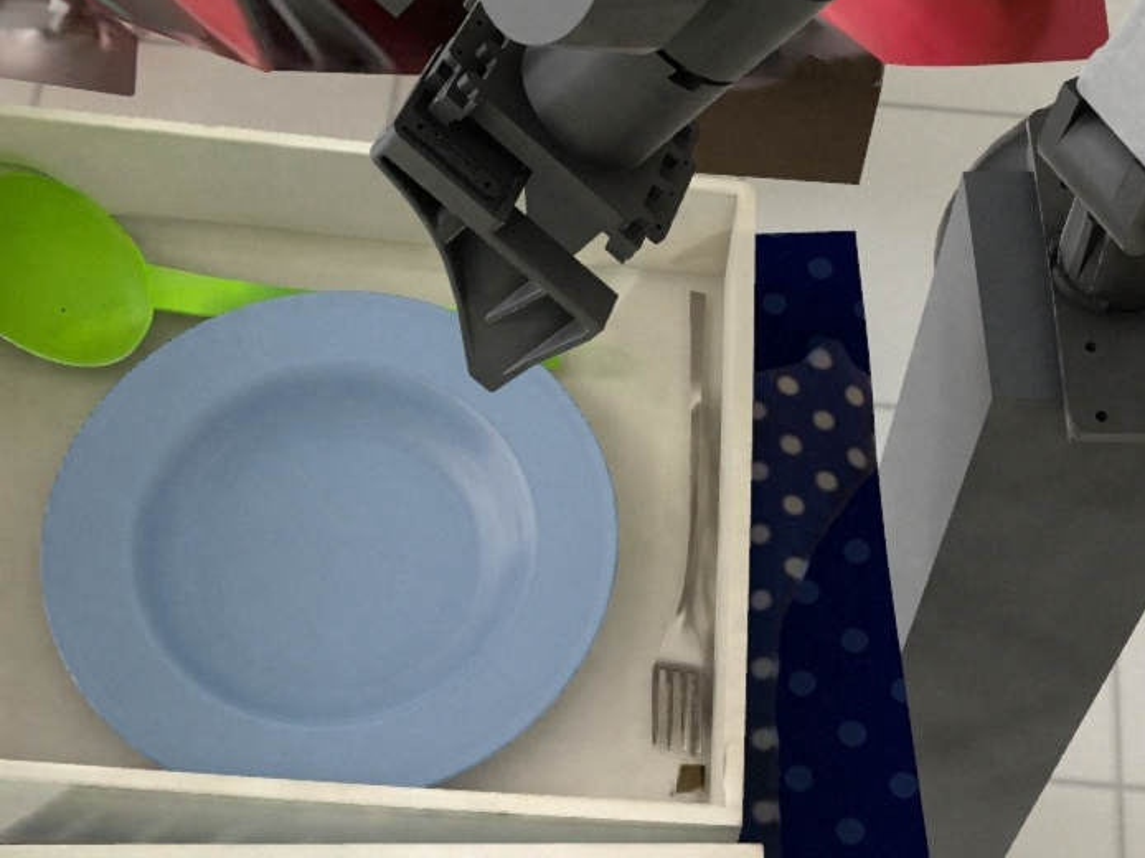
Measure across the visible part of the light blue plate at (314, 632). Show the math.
Real size ~ 26.2 cm
Edge pixels: (44, 516), (618, 554)
Size in the image = sqrt((618 - 44)**2 + (554 - 516)**2) = 575 px
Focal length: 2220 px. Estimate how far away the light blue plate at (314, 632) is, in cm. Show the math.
Distance = focal length * real size / size in the image = 2220 * 26.2 / 575 = 101.2 cm
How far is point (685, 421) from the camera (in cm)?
109.2
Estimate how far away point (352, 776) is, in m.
0.96
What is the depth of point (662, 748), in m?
1.00
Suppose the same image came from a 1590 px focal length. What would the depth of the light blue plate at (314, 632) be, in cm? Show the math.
Distance = focal length * real size / size in the image = 1590 * 26.2 / 575 = 72.4 cm
